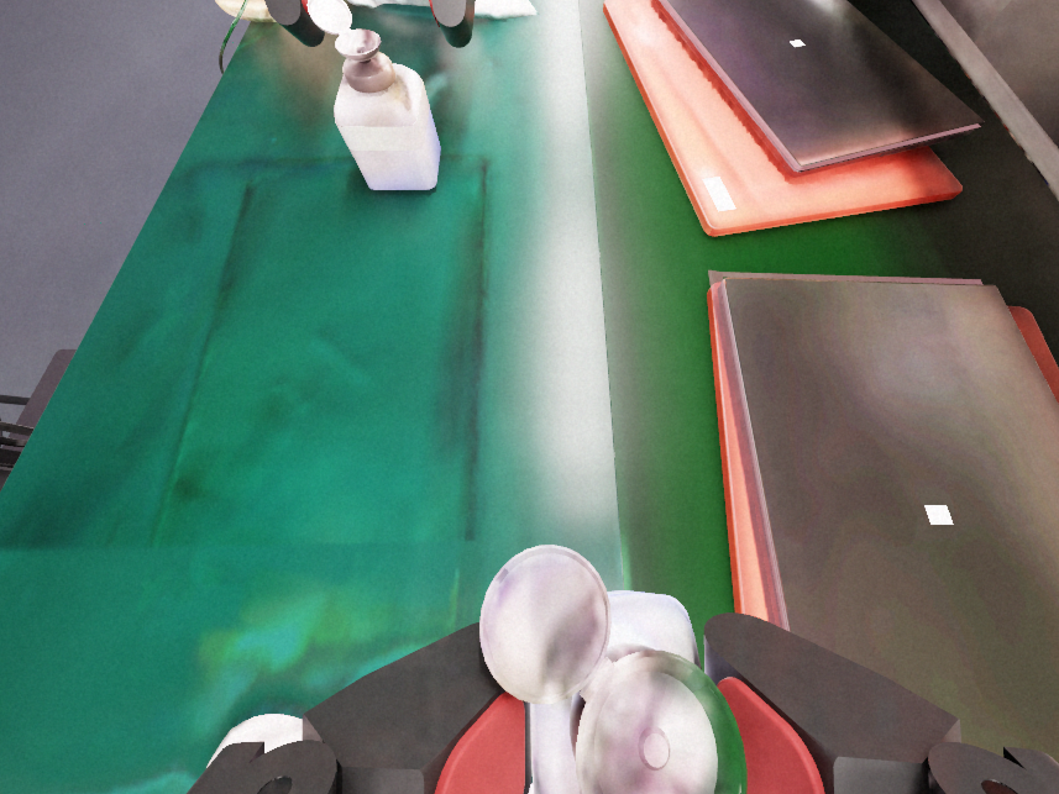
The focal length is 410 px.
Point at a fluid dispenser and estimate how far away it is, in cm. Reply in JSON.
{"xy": [389, 129], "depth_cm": 32.7}
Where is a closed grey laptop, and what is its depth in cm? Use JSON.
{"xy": [869, 108], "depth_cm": 41.7}
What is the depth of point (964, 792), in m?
0.077
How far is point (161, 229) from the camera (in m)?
0.363
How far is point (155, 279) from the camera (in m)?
0.340
